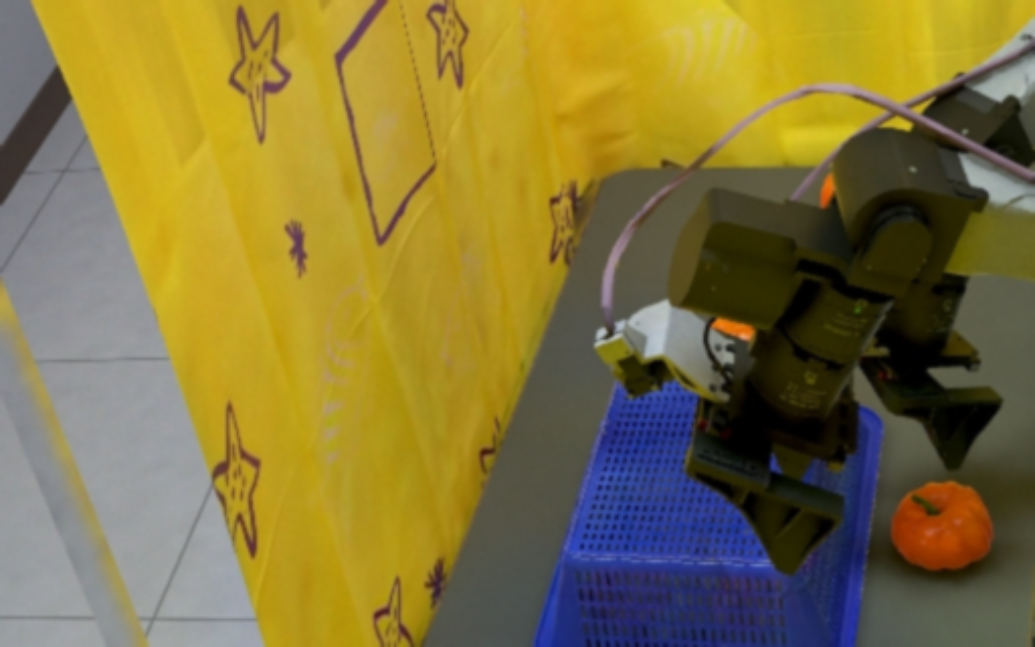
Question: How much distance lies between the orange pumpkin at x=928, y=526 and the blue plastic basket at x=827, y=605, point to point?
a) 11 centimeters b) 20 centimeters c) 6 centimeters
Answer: a) 11 centimeters

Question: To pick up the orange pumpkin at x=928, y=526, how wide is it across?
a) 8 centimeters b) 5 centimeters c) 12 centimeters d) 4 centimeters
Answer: a) 8 centimeters

